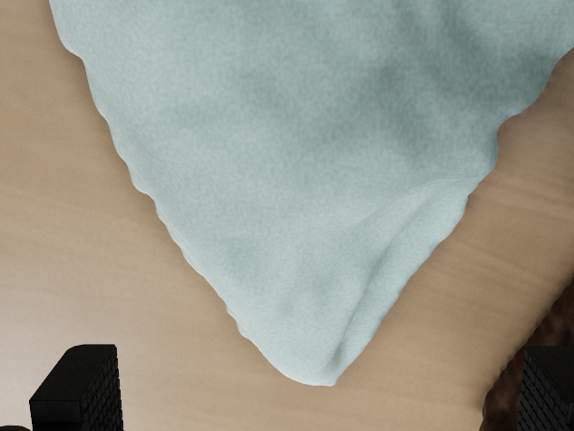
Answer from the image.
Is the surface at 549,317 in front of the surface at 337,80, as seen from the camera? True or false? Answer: false
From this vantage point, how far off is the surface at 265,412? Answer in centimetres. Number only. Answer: 21.5
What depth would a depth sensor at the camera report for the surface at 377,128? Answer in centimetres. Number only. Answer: 12.2
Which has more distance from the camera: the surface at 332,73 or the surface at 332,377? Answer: surface at 332,377
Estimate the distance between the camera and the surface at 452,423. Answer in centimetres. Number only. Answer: 21.7
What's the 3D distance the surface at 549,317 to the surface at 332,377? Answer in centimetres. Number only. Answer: 6.5
